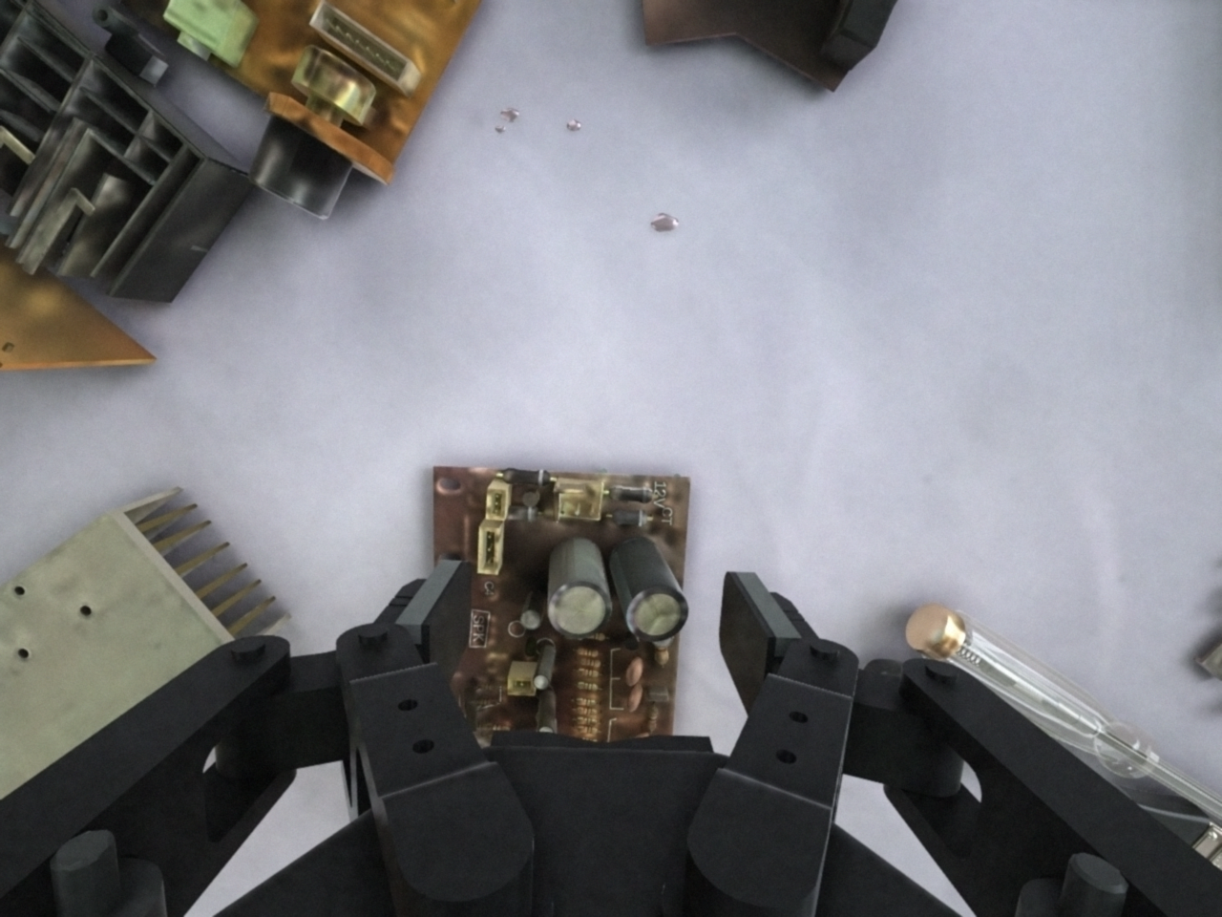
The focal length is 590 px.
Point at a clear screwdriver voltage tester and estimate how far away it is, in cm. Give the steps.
Location: (1065, 721)
Opposite edges: (1054, 737), (1083, 689)
Size in pixels = sqrt((1083 - 1054)^2 + (737 - 689)^2) = 56 px
Actual size ≈ 1.8 cm
Depth = focal length * actual size / size in pixels = 590 * 1.8 / 56 = 19.0 cm
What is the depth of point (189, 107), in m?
0.159
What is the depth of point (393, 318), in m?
0.171
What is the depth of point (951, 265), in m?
0.170
